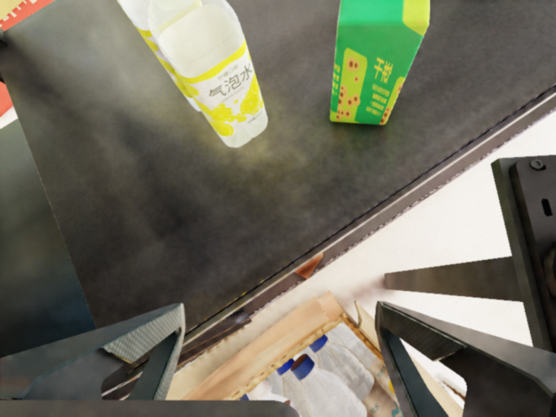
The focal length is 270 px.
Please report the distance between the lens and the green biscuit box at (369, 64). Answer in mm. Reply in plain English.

The depth of the green biscuit box at (369, 64) is 200 mm.

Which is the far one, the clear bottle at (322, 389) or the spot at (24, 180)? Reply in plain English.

Between the spot at (24, 180) and the clear bottle at (322, 389), the one that lies farther from the camera is the spot at (24, 180).

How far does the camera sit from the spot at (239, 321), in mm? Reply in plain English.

The spot at (239, 321) lies at roughly 596 mm from the camera.

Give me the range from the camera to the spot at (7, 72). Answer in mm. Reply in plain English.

The spot at (7, 72) appears at a camera distance of 362 mm.

